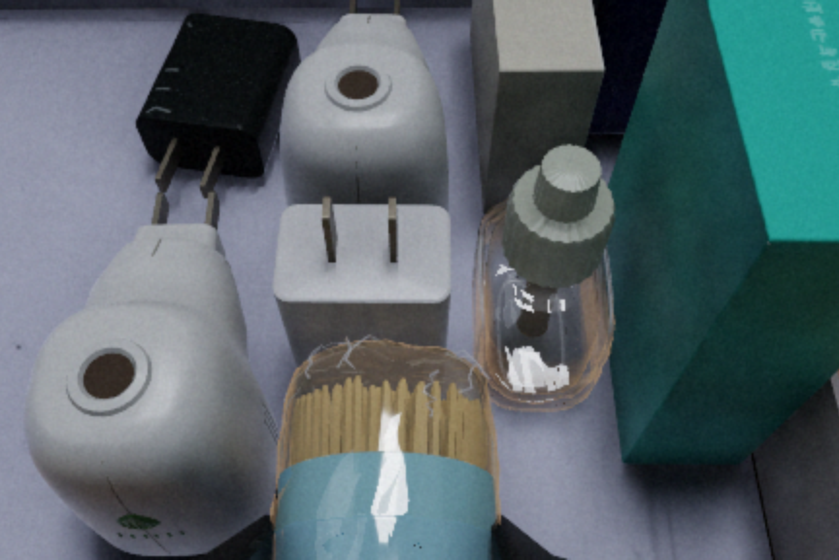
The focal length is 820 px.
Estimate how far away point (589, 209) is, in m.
0.15
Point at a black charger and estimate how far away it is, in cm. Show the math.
Position in the image: (216, 129)
Edges: (194, 169), (240, 19)
Size in pixels = √((240 − 194)² + (169 − 19)²) = 157 px
Actual size ≈ 4.5 cm
Depth = focal length × actual size / size in pixels = 820 × 4.5 / 157 = 23.5 cm
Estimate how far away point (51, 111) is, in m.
0.24
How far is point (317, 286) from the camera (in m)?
0.16
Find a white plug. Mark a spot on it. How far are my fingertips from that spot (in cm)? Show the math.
Where the fingertips would meet: pixel (387, 527), depth ≈ 15.8 cm
White plug: pixel (146, 463), depth ≈ 13.7 cm
Ahead = object depth − fingertip depth = 13.7 − 15.8 = -2.1 cm
Right of the fingertips ≈ -4.0 cm
Down from the fingertips ≈ -1.7 cm
Total distance = √(ahead² + right² + down²) = √((-2.1)² + (-4.0)² + (-1.7)²) = 4.8 cm
